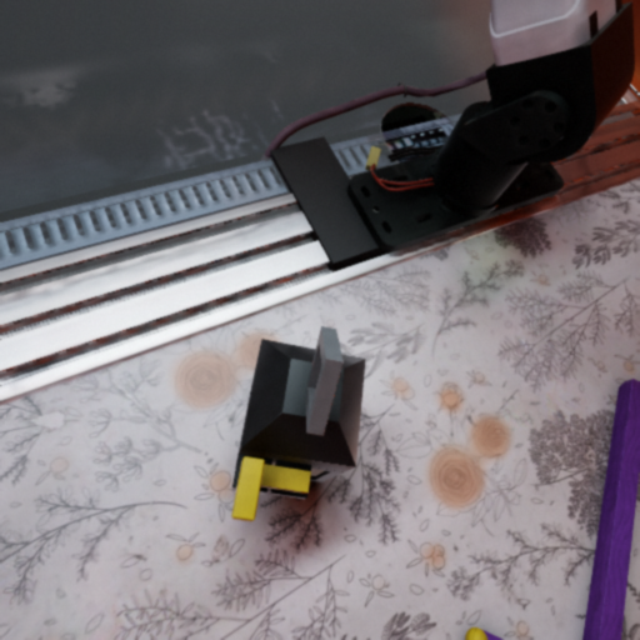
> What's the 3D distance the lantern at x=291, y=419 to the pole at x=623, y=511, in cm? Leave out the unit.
25.6
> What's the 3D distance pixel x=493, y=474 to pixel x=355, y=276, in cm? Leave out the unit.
17.3
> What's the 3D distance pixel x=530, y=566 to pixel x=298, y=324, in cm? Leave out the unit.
22.2
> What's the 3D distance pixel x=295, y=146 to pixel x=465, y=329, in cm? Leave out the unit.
20.9
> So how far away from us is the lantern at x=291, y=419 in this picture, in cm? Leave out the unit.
20.8
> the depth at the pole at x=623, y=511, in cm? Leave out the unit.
31.3
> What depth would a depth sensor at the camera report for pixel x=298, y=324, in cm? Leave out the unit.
33.9
